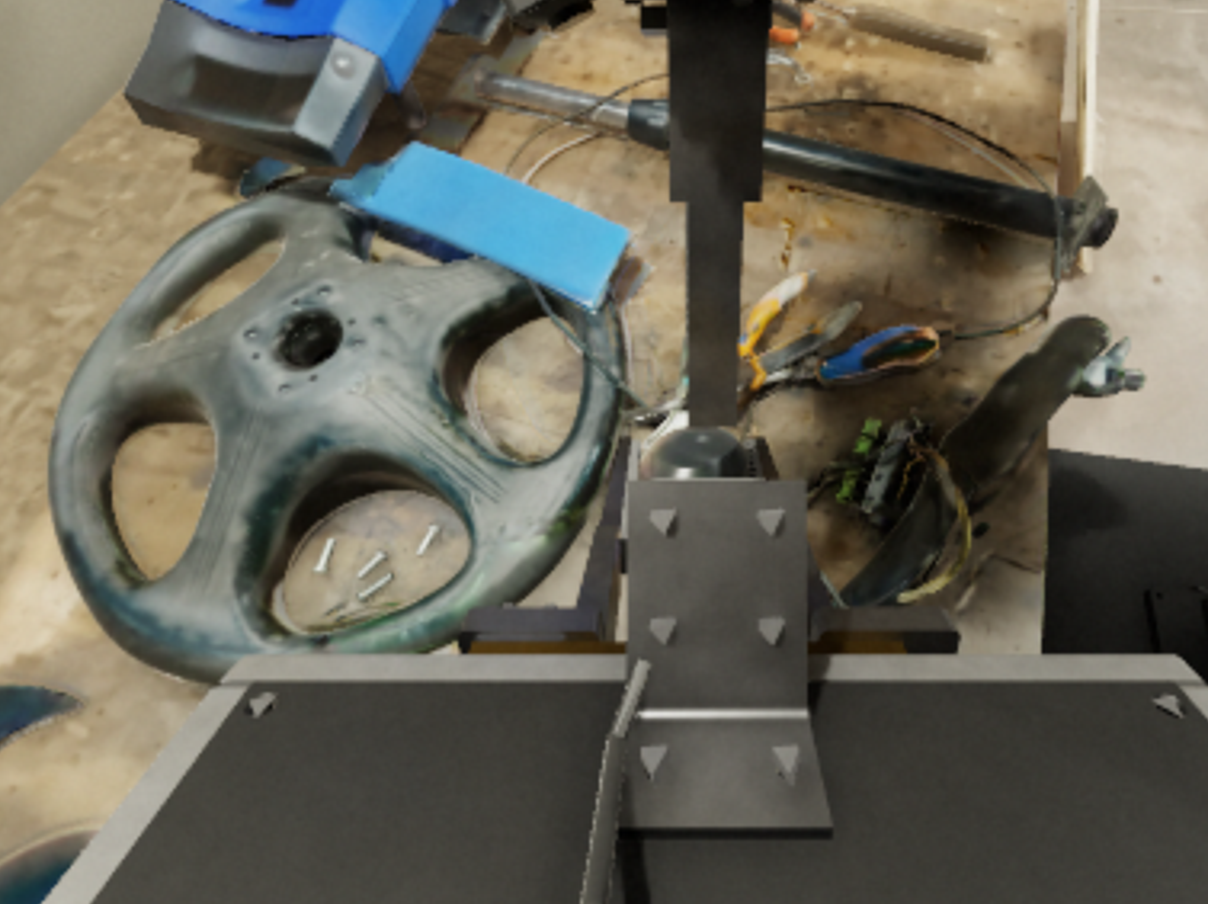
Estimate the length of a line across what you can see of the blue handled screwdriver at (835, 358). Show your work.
Actual size ≈ 12.2 cm
Edge pixels: (778, 369), (938, 339)
Size in pixels = √((938 - 778)² + (369 - 339)²) = 163 px
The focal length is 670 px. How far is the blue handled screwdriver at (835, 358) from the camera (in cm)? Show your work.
Depth = focal length × actual size / size in pixels = 670 × 12.2 / 163 = 50.1 cm
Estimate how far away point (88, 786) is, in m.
0.39
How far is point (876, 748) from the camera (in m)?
0.10
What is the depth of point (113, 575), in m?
0.42
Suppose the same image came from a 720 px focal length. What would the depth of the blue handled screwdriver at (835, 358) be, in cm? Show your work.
Depth = focal length × actual size / size in pixels = 720 × 12.2 / 163 = 53.9 cm
